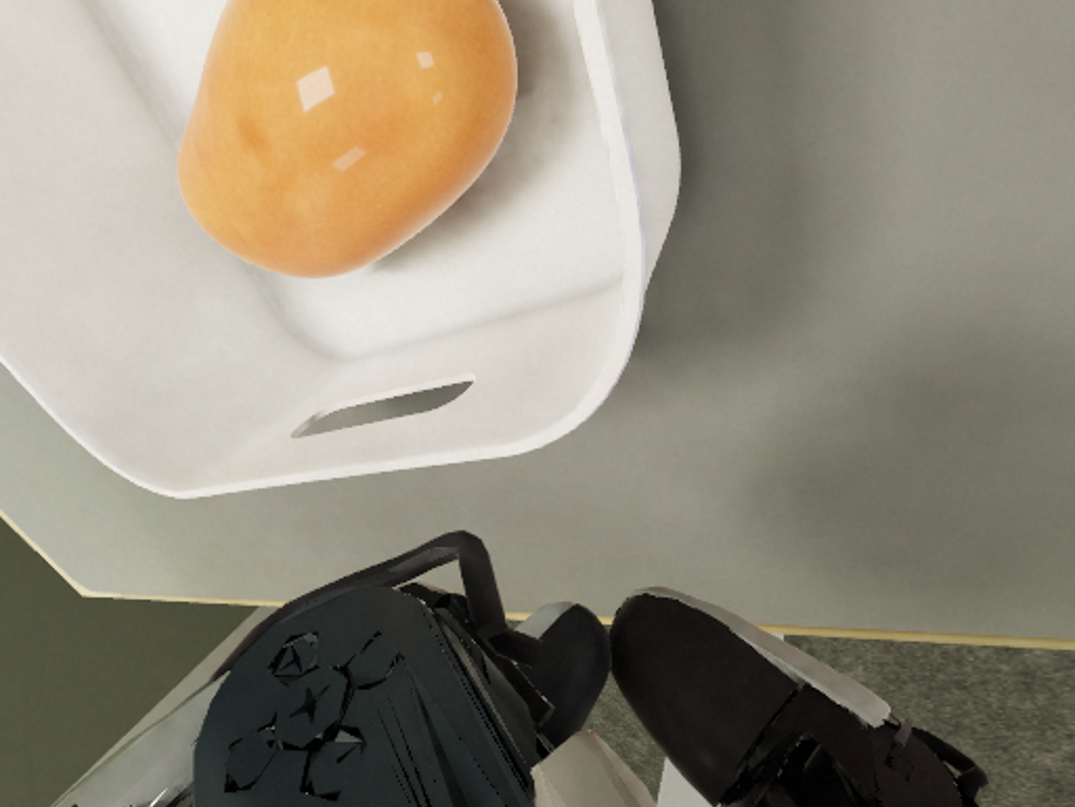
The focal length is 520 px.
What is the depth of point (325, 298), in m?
0.217
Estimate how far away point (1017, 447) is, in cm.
16.0
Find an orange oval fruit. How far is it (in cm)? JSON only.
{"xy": [296, 137], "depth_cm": 12.1}
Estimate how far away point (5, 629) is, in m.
0.733
